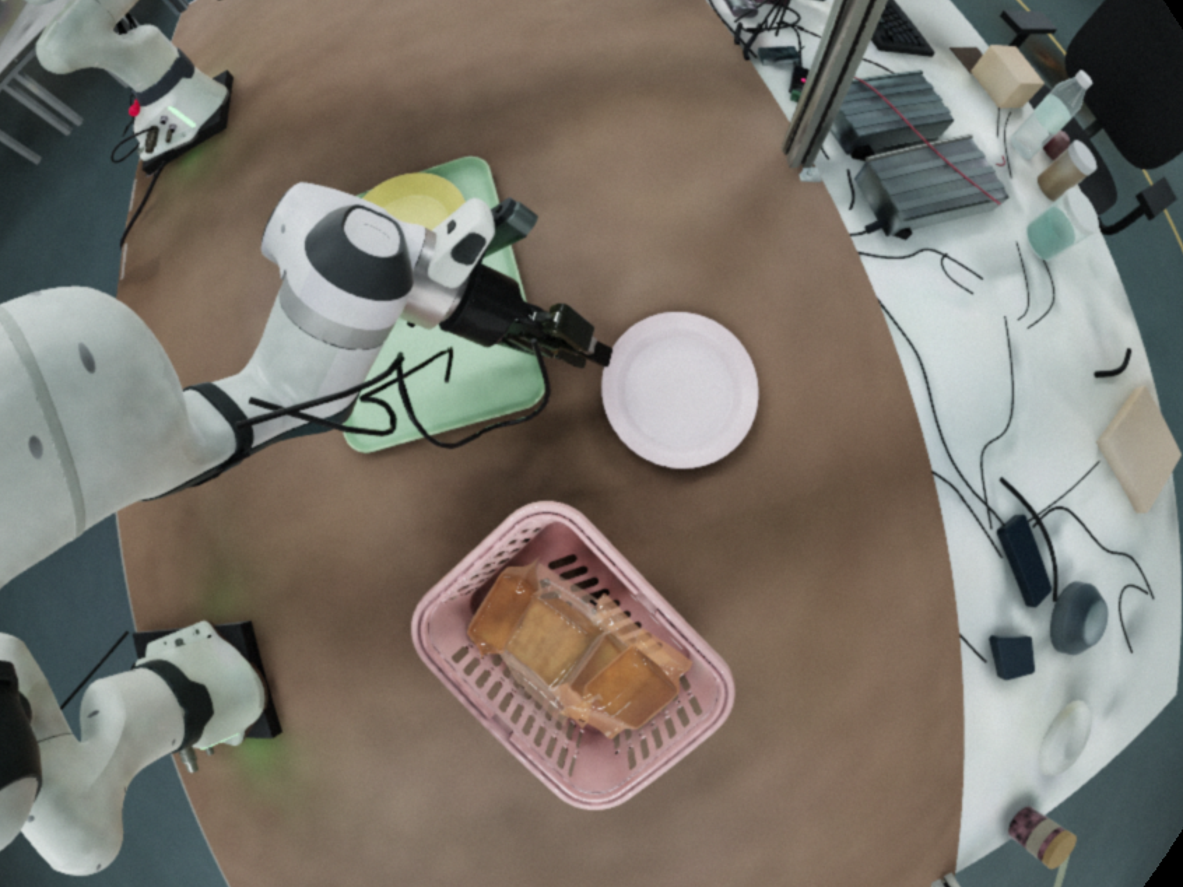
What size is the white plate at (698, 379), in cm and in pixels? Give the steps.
True size ≈ 18.4 cm
Opposite edges: (679, 311), (679, 468)
Apparent size = 468 − 311 = 157 px
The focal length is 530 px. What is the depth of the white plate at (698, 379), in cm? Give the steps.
Distance = focal length × true size / apparent size = 530 × 18.4 / 157 = 62.1 cm
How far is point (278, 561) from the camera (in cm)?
64.1
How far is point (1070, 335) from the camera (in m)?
0.533
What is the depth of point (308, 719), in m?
0.604
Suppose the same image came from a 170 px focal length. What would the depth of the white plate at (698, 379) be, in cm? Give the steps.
Distance = focal length × true size / apparent size = 170 × 18.4 / 157 = 19.9 cm
